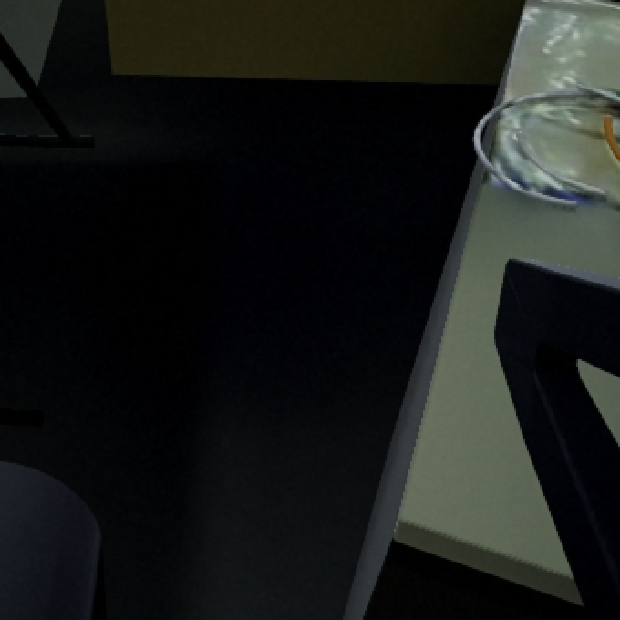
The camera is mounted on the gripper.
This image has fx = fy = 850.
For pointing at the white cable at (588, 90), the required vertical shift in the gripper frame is down.
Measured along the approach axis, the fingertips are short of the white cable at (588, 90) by 36.2 centimeters.
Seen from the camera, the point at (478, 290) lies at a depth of 39.2 centimeters.
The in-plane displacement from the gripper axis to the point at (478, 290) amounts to 13.5 centimeters to the right and 13.3 centimeters down.
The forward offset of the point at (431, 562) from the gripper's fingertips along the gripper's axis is 13.3 centimeters.
